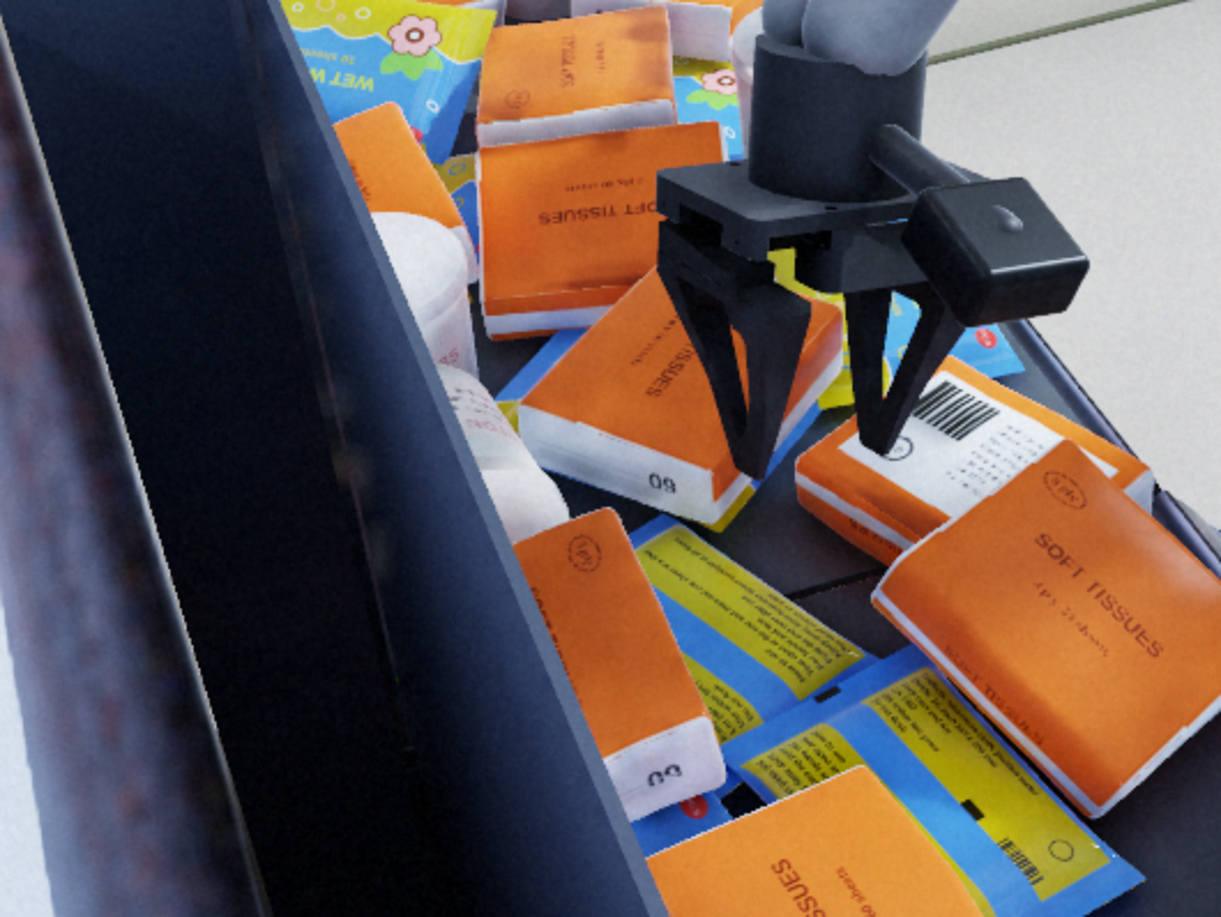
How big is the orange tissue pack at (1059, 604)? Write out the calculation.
True size ≈ 10.9 cm
Endpoints: (964, 509), (1190, 735)
Size in pixels = sqrt((1190 - 964)^2 + (735 - 509)^2) = 320 px
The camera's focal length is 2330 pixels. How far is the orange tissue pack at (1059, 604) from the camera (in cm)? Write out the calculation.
Distance = focal length * true size / size in pixels = 2330 * 10.9 / 320 = 79.4 cm
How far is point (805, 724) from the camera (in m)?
0.83
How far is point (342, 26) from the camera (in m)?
1.13
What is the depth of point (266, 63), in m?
0.66
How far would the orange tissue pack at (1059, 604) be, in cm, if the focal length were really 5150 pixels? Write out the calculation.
Distance = focal length * true size / size in pixels = 5150 * 10.9 / 320 = 175.4 cm
